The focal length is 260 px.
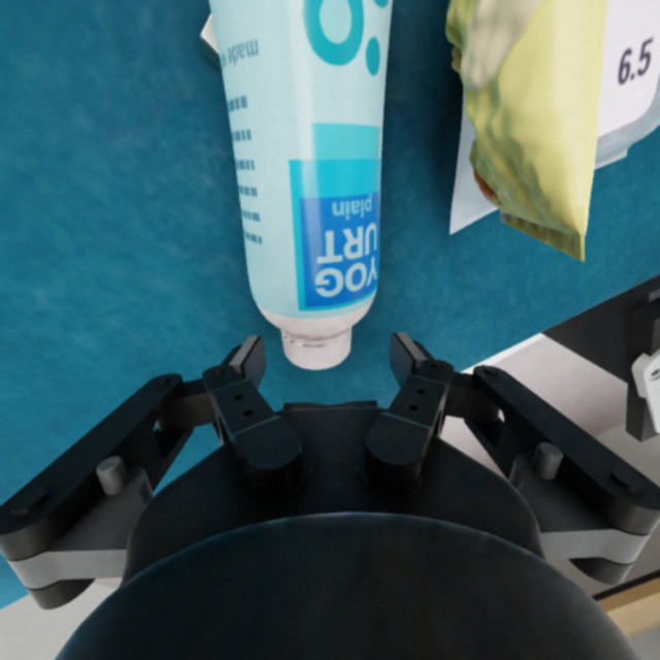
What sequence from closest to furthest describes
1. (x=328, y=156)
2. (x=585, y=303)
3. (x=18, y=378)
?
(x=328, y=156) < (x=18, y=378) < (x=585, y=303)

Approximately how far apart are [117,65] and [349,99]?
4.45 inches

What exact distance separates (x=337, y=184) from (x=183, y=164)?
9.5 cm

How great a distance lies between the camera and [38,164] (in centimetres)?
12.7

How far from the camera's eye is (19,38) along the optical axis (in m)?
0.108

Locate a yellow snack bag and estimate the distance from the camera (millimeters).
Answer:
[551, 64], 62 millimeters

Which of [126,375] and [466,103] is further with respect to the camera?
[126,375]

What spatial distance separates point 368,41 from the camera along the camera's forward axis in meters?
0.078

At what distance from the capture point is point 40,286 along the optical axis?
15.2 centimetres

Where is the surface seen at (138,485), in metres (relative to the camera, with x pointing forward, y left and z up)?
(0.067, 0.048, -0.039)

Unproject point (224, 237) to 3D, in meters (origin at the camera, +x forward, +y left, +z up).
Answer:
(0.155, 0.062, 0.054)

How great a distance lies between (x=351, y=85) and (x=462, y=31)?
0.124 ft

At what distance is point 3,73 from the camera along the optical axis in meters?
0.111

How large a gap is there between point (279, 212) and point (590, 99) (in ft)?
0.284

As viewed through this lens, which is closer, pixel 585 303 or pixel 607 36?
pixel 607 36

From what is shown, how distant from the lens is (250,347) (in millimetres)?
130

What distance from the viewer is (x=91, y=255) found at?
14.9cm

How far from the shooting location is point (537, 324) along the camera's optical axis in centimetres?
22.4
